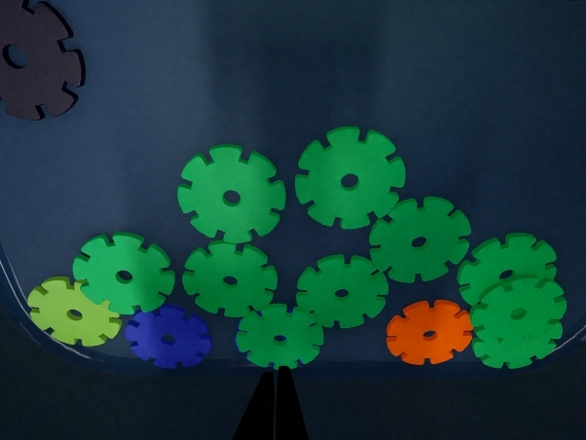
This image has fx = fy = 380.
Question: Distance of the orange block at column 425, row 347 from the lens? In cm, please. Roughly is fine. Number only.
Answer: 15

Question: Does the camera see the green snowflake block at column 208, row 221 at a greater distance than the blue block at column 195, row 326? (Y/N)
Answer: N

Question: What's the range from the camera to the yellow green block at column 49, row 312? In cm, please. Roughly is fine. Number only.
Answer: 14

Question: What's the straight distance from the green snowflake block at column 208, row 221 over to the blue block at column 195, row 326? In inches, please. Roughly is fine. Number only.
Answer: 2

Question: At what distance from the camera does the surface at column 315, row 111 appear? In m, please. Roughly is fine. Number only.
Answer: 0.10

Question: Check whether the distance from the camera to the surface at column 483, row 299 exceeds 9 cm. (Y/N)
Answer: Y

